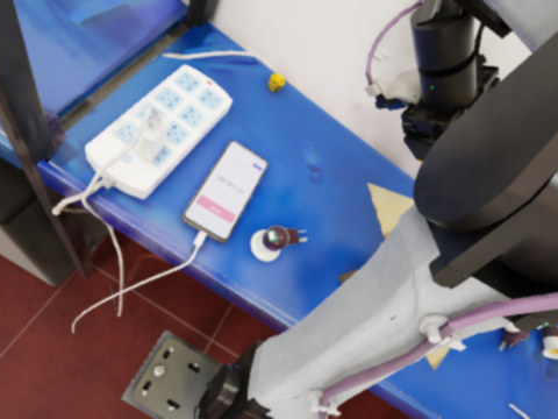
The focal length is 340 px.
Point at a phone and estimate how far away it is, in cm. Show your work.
Pixel: (227, 177)
Edges: (205, 179), (246, 205)
Apparent size = sqrt((246 - 205)^2 + (205 - 179)^2) = 49 px
Actual size: about 7.2 cm
Depth = focal length * actual size / apparent size = 340 * 7.2 / 49 = 50.0 cm
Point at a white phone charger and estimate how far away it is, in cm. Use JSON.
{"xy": [152, 130], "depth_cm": 40.6}
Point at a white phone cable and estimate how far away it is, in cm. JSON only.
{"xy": [197, 240], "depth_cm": 46.4}
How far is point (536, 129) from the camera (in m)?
0.12
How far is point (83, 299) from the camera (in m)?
1.07
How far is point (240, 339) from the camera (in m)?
1.21
